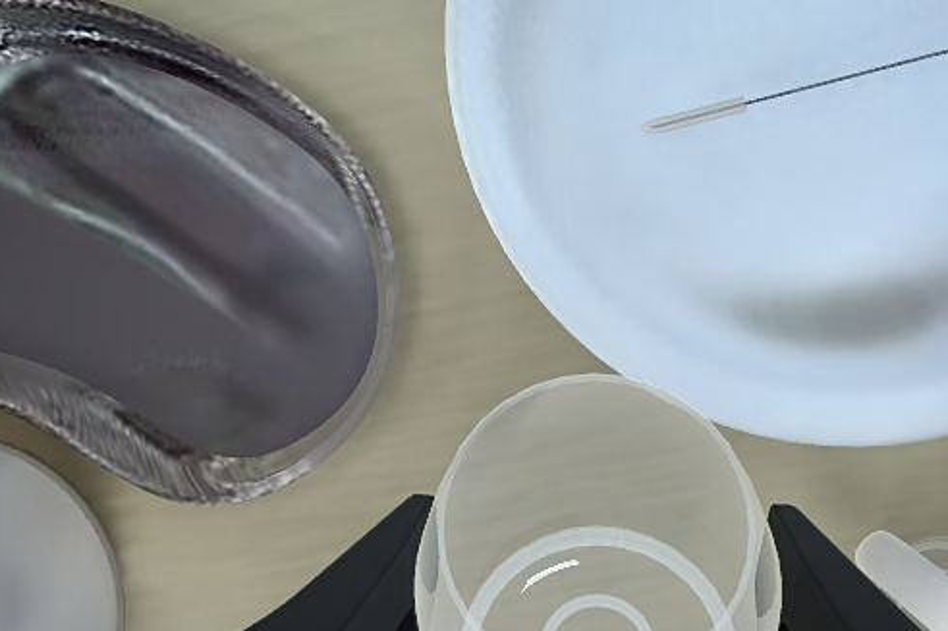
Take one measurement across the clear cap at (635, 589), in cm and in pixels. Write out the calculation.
Real size ≈ 3.7 cm
Opposite edges: (415, 589), (781, 589)
Size in pixels = 781 - 415 = 366 px
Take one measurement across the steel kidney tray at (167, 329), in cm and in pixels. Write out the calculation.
Real size ≈ 14.2 cm
Opposite edges: (165, 23), (165, 499)
Size in pixels = 499 - 23 = 476 px
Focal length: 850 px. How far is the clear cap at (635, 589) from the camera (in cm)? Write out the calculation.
Depth = focal length · real size / size in pixels = 850 · 3.7 / 366 = 8.6 cm
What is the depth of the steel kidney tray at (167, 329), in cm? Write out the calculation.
Depth = focal length · real size / size in pixels = 850 · 14.2 / 476 = 25.4 cm
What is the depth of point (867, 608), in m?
0.080
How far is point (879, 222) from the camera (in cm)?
25.6
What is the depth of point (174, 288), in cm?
27.4
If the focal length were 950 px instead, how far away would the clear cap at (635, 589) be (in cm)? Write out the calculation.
Depth = focal length · real size / size in pixels = 950 · 3.7 / 366 = 9.6 cm
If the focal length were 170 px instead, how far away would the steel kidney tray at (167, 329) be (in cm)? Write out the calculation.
Depth = focal length · real size / size in pixels = 170 · 14.2 / 476 = 5.1 cm
